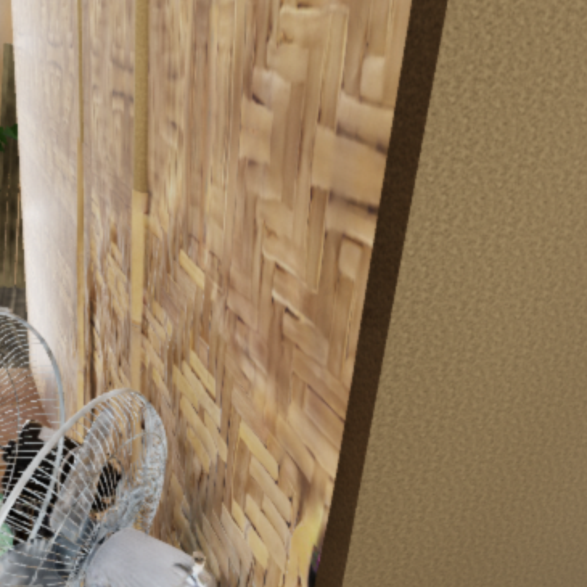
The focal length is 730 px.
Measure point (401, 295) to point (428, 264), straight line. Measure in metres.
0.04 m
Give an estimate of the distance between point (562, 470) and point (473, 309). Measure in metres.
0.31 m
Estimate how far from the lens point (563, 100) is. Measure in metres.
0.68 m
